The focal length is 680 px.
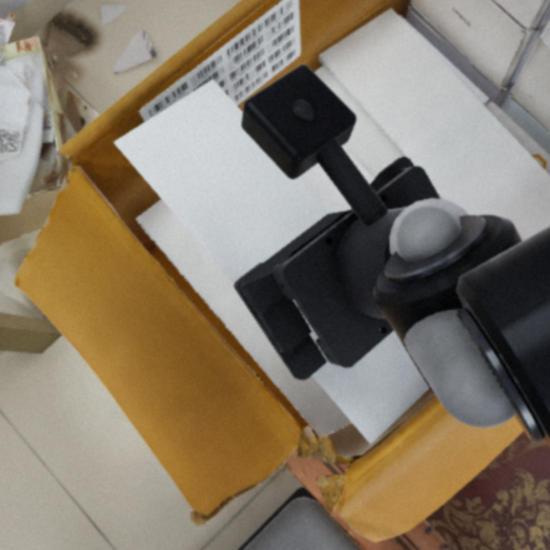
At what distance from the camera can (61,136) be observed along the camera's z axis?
144.7 centimetres

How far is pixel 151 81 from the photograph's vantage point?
48.9 centimetres

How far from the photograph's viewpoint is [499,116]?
610 mm

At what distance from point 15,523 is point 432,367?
1.448m

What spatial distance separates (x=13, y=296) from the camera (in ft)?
5.139

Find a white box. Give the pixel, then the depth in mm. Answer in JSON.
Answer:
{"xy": [535, 90], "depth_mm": 576}

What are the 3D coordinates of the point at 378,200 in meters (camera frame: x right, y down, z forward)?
(0.051, -0.036, 0.333)

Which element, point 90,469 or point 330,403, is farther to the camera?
point 90,469

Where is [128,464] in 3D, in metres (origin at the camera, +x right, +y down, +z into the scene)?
(-0.312, 0.405, 1.457)

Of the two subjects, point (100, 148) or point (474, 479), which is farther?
point (474, 479)

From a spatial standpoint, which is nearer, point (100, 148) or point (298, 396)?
point (100, 148)

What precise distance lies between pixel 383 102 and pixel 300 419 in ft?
0.974

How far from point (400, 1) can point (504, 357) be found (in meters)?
0.556

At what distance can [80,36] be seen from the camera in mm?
1728

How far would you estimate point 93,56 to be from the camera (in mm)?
1711

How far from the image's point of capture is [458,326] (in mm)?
221

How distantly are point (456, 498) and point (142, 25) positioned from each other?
146.8cm

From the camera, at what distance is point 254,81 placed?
57.3cm
